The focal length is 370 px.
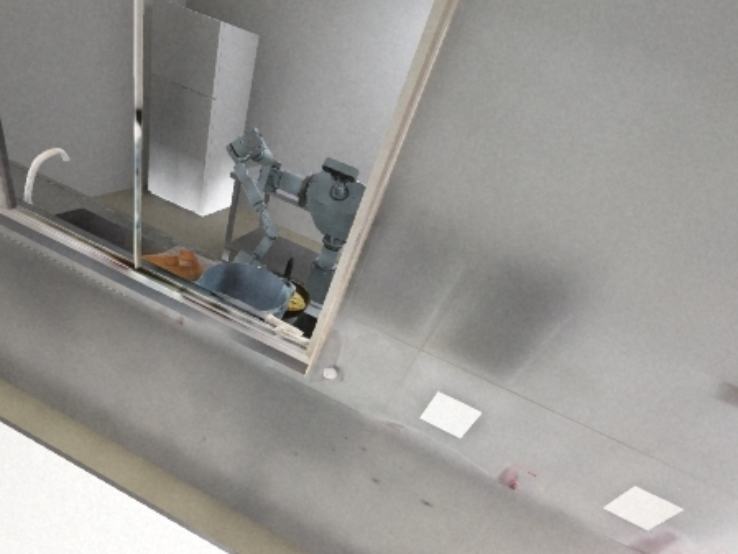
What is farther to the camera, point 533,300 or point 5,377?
point 5,377

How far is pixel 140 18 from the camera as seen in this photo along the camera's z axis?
0.822 m

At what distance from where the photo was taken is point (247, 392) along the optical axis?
1.253 metres

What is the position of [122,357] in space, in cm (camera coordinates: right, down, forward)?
(-102.6, 33.9, 134.5)

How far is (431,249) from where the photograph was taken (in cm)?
94.4

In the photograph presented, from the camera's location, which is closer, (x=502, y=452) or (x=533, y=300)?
(x=533, y=300)

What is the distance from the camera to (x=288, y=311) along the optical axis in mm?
1514

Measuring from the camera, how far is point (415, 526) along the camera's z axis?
1304 millimetres

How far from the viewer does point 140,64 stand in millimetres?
854

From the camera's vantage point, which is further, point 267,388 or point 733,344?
point 267,388

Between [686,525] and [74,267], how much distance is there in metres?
2.072

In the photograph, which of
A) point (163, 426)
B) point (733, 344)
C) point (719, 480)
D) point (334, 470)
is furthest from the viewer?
point (163, 426)

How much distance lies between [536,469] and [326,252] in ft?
4.847

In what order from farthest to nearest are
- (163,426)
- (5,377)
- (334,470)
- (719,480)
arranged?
(5,377) → (163,426) → (334,470) → (719,480)

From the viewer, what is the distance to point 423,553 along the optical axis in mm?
1348

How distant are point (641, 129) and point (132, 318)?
4.895 feet

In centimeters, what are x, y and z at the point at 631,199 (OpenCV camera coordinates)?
(48.5, -12.8, 83.5)

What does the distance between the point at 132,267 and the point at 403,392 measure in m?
0.910

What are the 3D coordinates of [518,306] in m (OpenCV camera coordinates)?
(0.336, 0.089, 0.948)

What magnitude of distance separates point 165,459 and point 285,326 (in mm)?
1129

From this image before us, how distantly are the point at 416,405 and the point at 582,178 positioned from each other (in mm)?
692

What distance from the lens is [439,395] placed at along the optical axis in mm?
1079

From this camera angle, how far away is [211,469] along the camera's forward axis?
1481 mm
